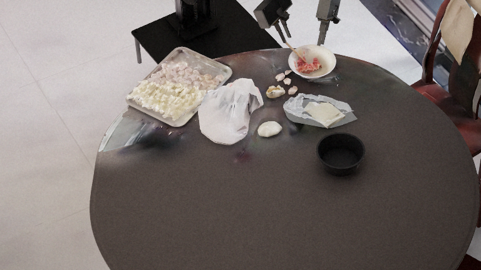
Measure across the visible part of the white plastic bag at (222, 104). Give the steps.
Physical size ≈ 18.8 cm
Opposite edges: (205, 95), (249, 119)
Size in pixels = √((249 - 205)² + (119 - 95)²) = 50 px
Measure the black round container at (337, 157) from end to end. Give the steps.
Physical size ≈ 16.5 cm
Opposite edges: (331, 133), (352, 173)
Size in pixels = √((352 - 331)² + (173 - 133)²) = 45 px
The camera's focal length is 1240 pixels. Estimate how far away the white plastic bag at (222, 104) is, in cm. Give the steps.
Distance = focal length · physical size / size in pixels = 1240 · 18.8 / 50 = 466.2 cm
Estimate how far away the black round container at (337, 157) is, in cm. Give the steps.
Distance = focal length · physical size / size in pixels = 1240 · 16.5 / 45 = 454.7 cm
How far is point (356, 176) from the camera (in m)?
4.298
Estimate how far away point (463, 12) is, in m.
4.703
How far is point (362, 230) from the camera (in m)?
4.134
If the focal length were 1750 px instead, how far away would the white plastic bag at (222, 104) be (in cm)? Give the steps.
Distance = focal length · physical size / size in pixels = 1750 · 18.8 / 50 = 658.0 cm
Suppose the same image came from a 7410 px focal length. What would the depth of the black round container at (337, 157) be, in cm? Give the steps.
Distance = focal length · physical size / size in pixels = 7410 · 16.5 / 45 = 2717.0 cm
